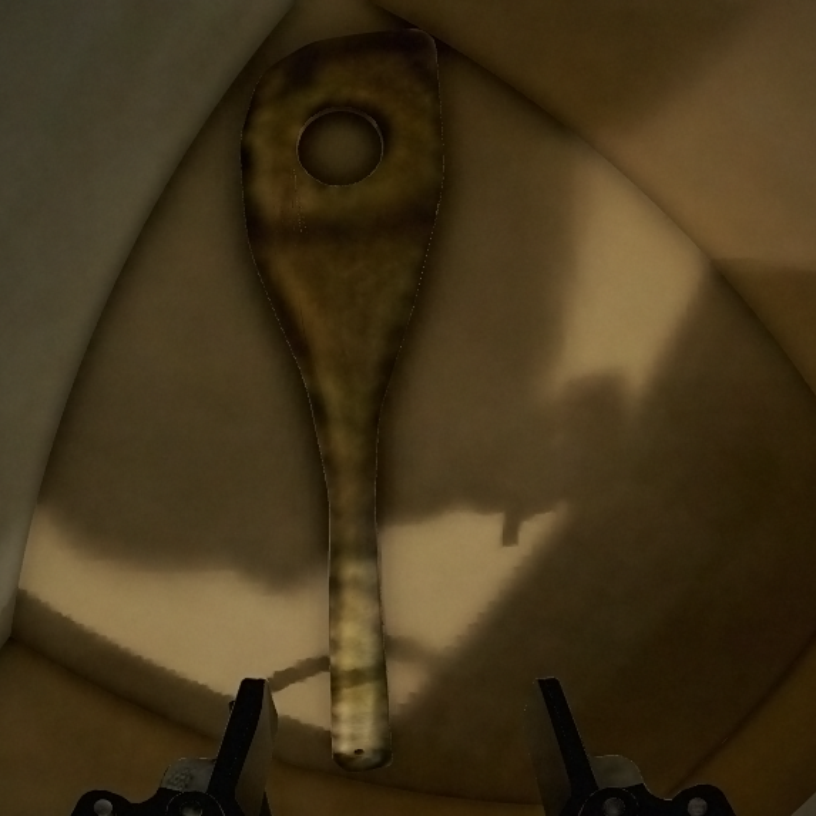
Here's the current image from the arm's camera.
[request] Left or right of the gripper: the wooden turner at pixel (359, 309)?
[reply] Left
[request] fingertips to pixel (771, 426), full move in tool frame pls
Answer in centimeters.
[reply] Right: 17.3 cm, up: 4.9 cm, forward: 7.4 cm
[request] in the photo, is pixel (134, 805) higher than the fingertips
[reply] No
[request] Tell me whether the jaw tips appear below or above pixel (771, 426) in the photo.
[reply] Below
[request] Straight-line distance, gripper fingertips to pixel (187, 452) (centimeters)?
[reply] ~9.8 cm
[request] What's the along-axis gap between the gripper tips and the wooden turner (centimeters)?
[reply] ~4.4 cm
